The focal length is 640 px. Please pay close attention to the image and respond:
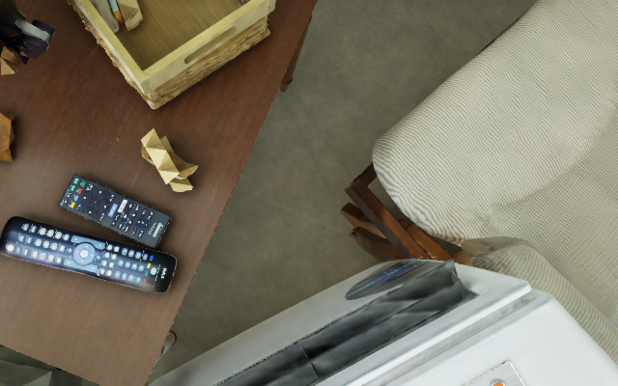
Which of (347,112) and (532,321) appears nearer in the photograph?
(532,321)

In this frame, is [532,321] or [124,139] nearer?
[532,321]

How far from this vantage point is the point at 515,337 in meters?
0.590

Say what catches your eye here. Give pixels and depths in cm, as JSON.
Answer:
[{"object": "larger black remote", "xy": [84, 249], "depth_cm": 76.1}]

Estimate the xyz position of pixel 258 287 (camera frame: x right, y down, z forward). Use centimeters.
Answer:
(-10.9, 20.3, 137.6)

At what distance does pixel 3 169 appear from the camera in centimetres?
79.5

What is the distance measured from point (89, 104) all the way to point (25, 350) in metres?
0.312

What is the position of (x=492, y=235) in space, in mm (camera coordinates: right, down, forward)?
(280, 65, 975)

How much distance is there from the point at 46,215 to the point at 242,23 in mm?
338

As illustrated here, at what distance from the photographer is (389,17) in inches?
59.85

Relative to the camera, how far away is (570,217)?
1.003 meters

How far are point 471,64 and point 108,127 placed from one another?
1.815 ft

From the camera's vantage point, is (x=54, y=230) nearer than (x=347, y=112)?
Yes

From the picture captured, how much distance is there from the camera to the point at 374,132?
4.815 ft

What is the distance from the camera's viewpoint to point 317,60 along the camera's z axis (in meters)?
1.480

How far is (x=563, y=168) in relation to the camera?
1.016 metres

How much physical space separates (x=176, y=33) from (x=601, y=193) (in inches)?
27.44

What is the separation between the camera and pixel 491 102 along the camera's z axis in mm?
974
